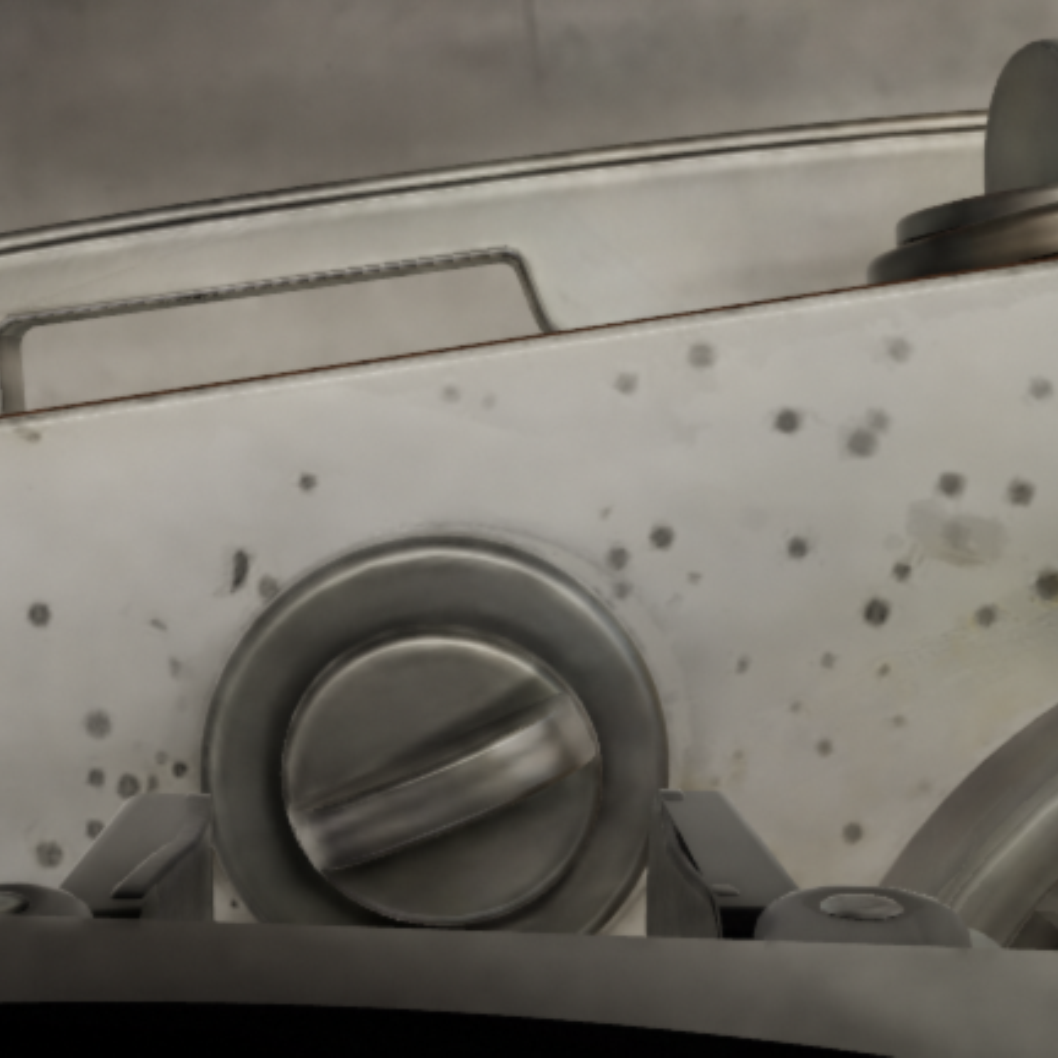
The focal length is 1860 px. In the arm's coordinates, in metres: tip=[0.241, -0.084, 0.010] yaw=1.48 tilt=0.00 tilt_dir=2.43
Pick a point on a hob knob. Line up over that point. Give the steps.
Hob knob: pixel (424, 745)
Where the gripper would land: (431, 792)
Offset right in the picture ≈ -0.001 m
Offset up in the picture ≈ 0.003 m
Picture right, in the arm's axes = (cos(yaw), sin(yaw)) = (cos(1.48), sin(1.48)) = (0.091, 0.996)
Picture up, in the arm's axes = (-sin(yaw), cos(yaw)) = (-0.996, 0.091)
Move = offset right × picture right + offset up × picture up = -0.001 × (0.091, 0.996) + 0.003 × (-0.996, 0.091) = (-0.003, -0.001) m
Target = tip + move = (0.241, -0.084) + (-0.003, -0.001) = (0.238, -0.085) m
Distance to move = √((-0.003)² + (-0.001)²) = 0.003 m
Lined up to begin with (within 0.02 m)? 0.003 < 0.02, so yes
